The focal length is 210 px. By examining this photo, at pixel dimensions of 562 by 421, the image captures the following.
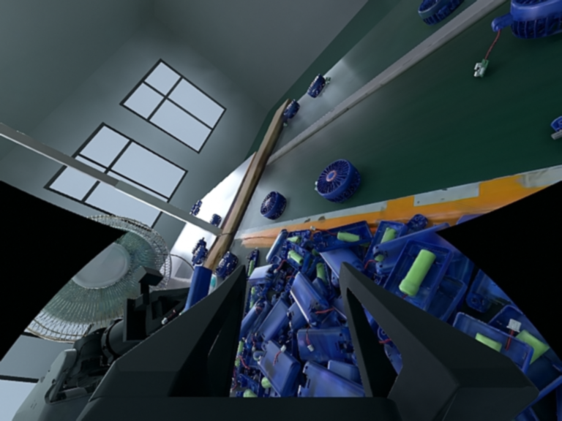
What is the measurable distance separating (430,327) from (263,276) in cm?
39.3

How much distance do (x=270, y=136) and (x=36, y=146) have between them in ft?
2.824

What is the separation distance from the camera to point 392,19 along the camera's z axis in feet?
2.230

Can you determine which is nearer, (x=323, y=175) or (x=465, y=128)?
(x=465, y=128)

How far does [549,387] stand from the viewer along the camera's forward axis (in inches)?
5.29

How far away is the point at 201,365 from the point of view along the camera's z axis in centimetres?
6.3

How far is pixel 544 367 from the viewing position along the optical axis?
0.146 meters

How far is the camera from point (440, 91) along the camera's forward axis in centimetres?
36.6

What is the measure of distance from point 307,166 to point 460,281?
1.678 ft

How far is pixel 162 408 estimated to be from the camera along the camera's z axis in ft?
0.147

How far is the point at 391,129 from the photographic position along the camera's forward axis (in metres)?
0.420

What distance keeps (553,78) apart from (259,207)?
725mm

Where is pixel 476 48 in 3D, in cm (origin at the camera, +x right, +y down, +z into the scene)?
(32.6, -27.0, 34.7)

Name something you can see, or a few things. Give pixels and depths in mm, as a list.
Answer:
- blue casing (306, 300): 310 mm

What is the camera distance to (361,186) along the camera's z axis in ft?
1.350

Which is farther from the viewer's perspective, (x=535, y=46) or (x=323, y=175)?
(x=323, y=175)

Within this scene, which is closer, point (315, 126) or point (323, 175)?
point (323, 175)

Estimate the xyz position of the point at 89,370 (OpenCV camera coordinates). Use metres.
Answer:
(-0.305, 0.256, 0.333)
